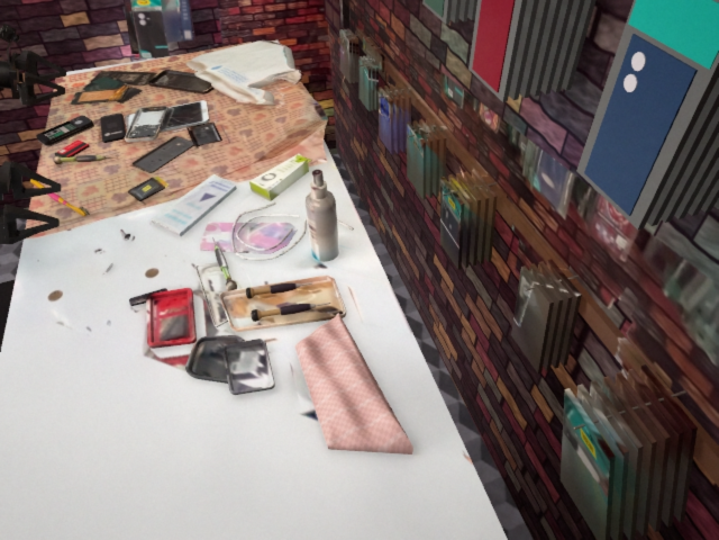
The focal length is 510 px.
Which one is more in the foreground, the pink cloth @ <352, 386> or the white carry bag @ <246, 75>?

The pink cloth is closer to the camera.

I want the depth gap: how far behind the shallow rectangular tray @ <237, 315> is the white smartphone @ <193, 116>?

42.8 cm behind.

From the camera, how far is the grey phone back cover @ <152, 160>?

Looks like 112.5 cm.

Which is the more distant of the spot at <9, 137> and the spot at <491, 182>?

I'd go with the spot at <9, 137>.

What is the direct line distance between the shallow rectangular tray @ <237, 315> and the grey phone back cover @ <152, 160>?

They're about 51.4 cm apart.

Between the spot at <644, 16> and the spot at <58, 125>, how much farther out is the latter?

It's 77.3 cm deeper.

